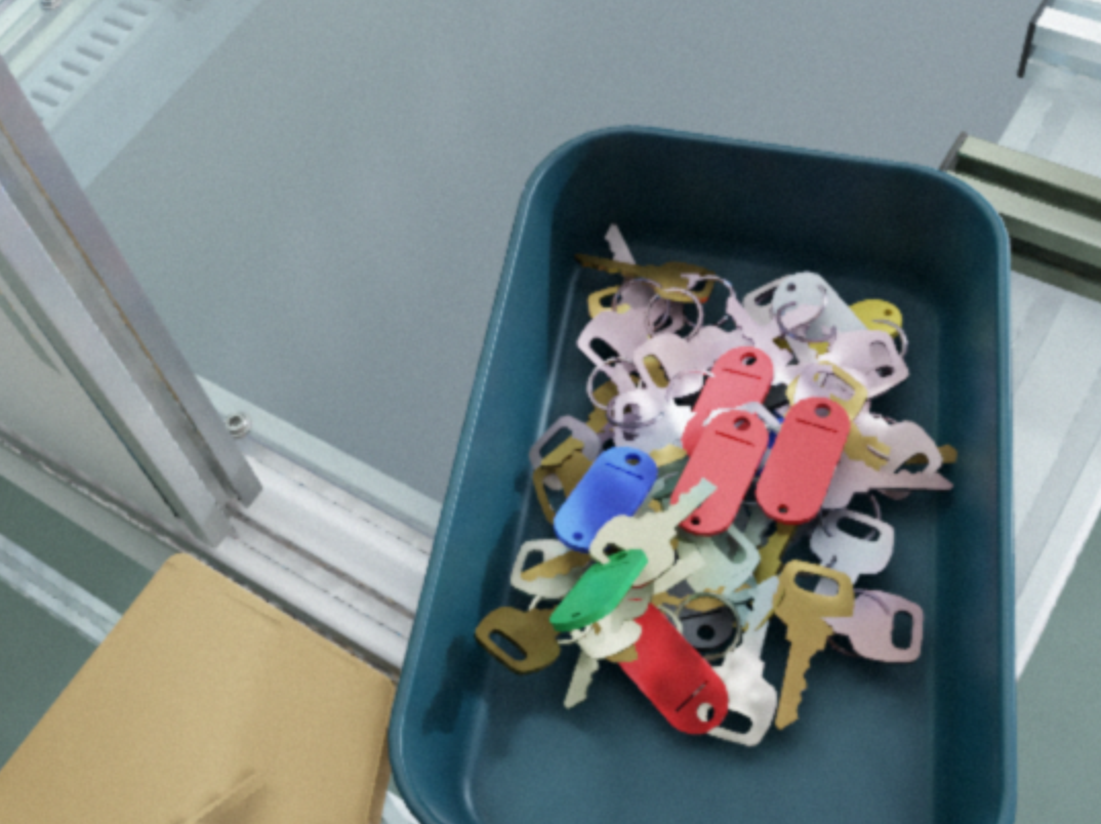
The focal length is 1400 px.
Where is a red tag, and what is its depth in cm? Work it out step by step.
Pixel: (800, 484)
Edges: (773, 448), (834, 472)
Apparent span = sqrt((834 - 773)**2 + (472 - 448)**2) = 66 px
Real span ~ 2.1 cm
Distance from the camera = focal length * real span / apparent span = 1400 * 2.1 / 66 = 44.5 cm
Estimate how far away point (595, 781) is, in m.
0.435
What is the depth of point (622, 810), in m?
0.429
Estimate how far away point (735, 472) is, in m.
0.461
